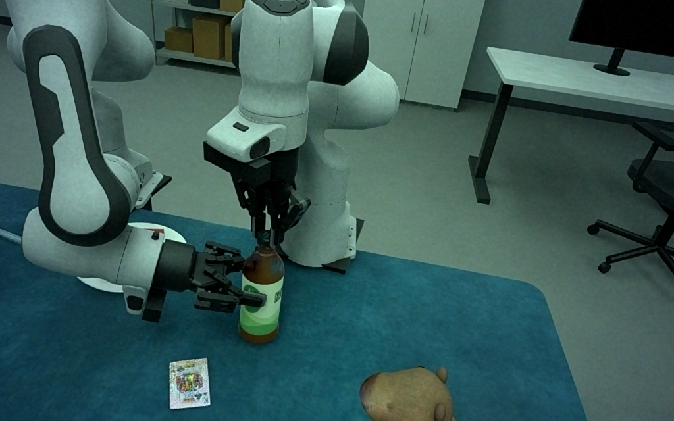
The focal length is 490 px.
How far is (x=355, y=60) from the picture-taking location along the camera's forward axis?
640 mm

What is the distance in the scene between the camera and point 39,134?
0.561 m

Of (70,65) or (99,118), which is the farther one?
(99,118)

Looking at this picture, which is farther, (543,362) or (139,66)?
(139,66)

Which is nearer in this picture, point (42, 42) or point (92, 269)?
point (42, 42)

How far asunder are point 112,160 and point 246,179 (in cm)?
21.9

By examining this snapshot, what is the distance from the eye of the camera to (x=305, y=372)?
2.543 feet

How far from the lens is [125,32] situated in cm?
91.3

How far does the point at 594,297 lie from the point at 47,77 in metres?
2.293

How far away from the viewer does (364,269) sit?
3.337ft

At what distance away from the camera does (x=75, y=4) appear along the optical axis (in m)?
0.583

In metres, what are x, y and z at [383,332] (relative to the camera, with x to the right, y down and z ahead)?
(0.083, 0.218, 0.870)

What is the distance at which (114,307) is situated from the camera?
2.770ft

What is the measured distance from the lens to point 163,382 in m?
0.729

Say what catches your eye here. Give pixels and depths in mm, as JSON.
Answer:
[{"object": "white king playing card", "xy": [182, 393], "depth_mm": 712}, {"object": "brown drink bottle", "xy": [257, 270], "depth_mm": 736}]

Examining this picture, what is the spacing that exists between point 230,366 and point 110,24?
0.643 meters

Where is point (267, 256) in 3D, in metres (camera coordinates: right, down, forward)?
(-0.105, 0.070, 0.738)

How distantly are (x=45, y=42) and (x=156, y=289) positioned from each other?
0.380 m
